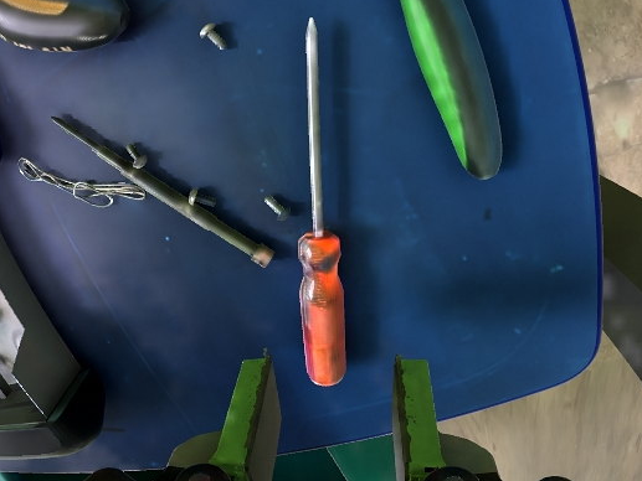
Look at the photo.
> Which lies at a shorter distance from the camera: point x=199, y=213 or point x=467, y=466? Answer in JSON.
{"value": "point x=467, y=466"}
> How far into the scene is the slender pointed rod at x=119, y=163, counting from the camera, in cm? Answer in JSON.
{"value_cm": 13.2}
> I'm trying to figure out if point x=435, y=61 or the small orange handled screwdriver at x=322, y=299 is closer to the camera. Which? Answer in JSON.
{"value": "point x=435, y=61"}
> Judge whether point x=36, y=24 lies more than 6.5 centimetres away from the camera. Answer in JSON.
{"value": true}
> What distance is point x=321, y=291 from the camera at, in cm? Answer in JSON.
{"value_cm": 13.5}
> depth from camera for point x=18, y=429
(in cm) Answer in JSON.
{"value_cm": 14.3}
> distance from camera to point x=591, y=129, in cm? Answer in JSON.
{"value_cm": 11.9}
